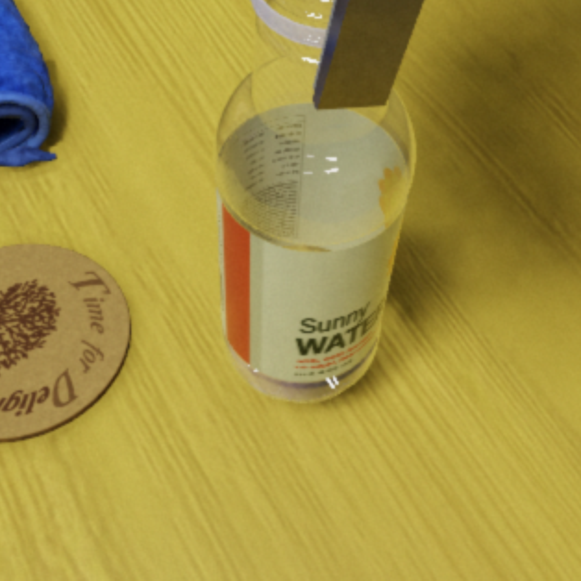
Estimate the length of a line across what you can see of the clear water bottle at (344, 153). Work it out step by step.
Actual span ≈ 6.0 cm
Opposite edges: (213, 153), (416, 153)
Apparent span = 416 − 213 = 203 px
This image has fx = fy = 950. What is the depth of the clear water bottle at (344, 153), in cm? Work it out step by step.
Depth = focal length × actual span ÷ apparent span = 950 × 6.0 ÷ 203 = 28.1 cm
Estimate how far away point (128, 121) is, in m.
0.489
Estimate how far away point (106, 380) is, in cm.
39.3
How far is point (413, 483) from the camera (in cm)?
38.3
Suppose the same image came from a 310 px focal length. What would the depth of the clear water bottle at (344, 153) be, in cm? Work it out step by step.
Depth = focal length × actual span ÷ apparent span = 310 × 6.0 ÷ 203 = 9.2 cm
